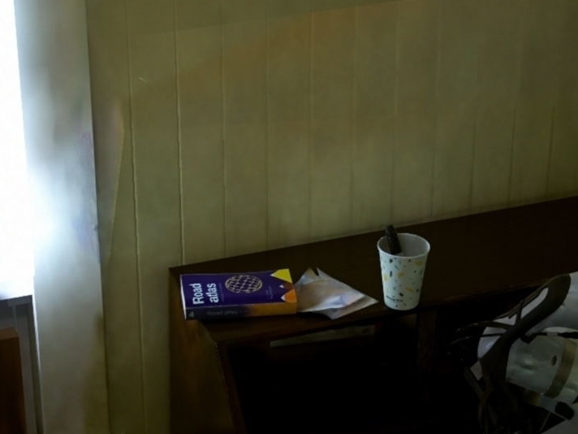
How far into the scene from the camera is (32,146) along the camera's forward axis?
112.84 inches

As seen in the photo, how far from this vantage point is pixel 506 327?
2.517 meters

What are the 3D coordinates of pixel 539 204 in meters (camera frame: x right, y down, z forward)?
(0.484, -0.024, 3.292)

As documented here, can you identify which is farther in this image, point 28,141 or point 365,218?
point 365,218

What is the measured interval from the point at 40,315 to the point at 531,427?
2.991ft

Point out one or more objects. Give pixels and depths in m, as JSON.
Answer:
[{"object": "purple book", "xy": [243, 287], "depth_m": 2.942}, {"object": "crumpled white paper", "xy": [312, 285], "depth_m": 2.992}, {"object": "white speckled paper cup", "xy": [407, 279], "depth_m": 2.900}]

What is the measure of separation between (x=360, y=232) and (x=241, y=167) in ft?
0.964

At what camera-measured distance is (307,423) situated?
306.9 centimetres

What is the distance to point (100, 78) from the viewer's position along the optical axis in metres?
2.873

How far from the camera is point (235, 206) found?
308.2 centimetres

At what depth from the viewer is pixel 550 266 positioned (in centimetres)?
307.5

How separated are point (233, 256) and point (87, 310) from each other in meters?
0.282

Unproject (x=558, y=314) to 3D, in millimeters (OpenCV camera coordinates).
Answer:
(383, 139, 2415)

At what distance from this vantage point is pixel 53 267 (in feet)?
9.792

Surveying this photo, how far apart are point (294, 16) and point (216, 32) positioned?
0.143 m

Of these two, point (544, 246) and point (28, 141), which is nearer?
point (28, 141)

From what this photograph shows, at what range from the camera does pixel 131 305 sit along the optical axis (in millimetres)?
3097

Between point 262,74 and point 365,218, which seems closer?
point 262,74
